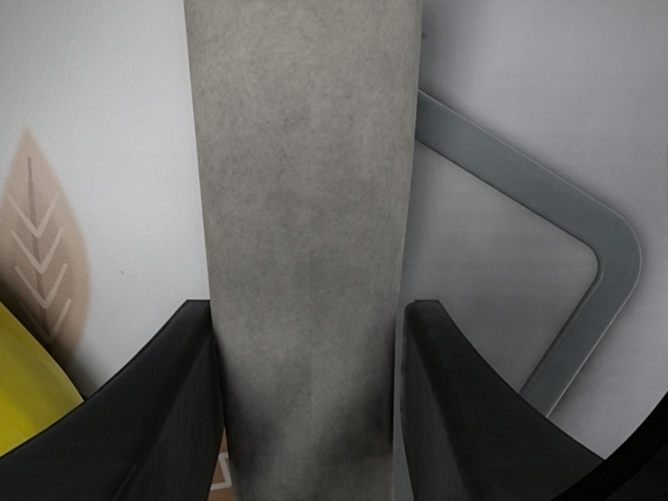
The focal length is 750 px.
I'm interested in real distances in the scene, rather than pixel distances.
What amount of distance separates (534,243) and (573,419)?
5.2 centimetres

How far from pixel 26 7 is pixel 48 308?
0.072 metres

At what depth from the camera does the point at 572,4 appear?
0.602 ft

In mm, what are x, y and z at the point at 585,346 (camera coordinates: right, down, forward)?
(62, 24, 185)

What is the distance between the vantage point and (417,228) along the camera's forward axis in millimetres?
182

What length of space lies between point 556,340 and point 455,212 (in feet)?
0.134

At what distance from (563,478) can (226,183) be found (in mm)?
60

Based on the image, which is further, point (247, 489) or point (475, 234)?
point (475, 234)

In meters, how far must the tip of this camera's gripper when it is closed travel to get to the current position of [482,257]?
0.066

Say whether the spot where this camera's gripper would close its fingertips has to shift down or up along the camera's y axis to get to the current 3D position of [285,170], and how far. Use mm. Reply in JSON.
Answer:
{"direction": "up", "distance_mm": 28}

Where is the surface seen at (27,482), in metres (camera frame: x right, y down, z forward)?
(-0.031, 0.024, 0.076)

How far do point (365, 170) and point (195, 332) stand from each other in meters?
0.035

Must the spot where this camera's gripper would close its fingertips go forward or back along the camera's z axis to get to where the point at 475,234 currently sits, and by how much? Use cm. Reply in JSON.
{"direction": "forward", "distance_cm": 4.9}

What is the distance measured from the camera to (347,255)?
0.112 m

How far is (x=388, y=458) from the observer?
4.99 inches

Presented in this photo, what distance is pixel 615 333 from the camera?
0.196 meters

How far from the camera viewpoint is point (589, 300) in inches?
7.20

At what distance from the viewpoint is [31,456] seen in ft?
0.268

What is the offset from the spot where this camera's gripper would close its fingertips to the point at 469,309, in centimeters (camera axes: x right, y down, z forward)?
(3.7, -0.2, 5.2)

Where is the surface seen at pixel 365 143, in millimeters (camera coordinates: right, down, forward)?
(5, -16, 108)

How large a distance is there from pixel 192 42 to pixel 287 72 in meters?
0.015

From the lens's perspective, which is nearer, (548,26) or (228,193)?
(228,193)

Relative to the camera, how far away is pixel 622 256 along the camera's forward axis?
0.595 feet

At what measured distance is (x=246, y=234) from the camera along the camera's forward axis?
0.109m

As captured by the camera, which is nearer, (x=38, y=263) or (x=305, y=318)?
(x=305, y=318)
